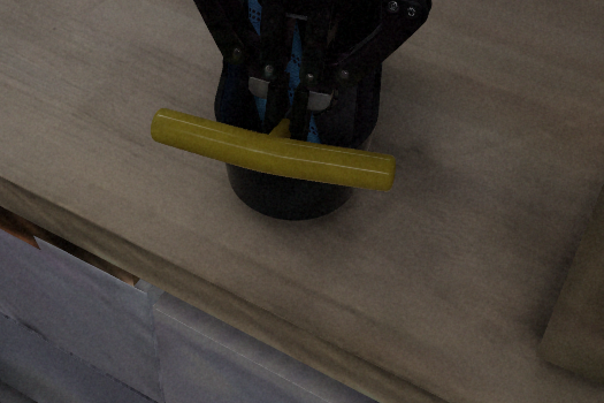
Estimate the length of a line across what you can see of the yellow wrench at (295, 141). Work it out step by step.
Actual span ≈ 12.7 cm
Edge pixels: (153, 118), (394, 158)
Apparent span = √((394 - 153)² + (158 - 118)²) = 244 px
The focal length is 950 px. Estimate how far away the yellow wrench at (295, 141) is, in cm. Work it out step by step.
Depth = focal length × actual span / apparent span = 950 × 12.7 / 244 = 49.4 cm
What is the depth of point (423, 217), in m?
0.570
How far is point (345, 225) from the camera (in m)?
0.566
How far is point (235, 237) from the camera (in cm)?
56.1
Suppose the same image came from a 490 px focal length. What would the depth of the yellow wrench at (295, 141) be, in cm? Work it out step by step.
Depth = focal length × actual span / apparent span = 490 × 12.7 / 244 = 25.5 cm
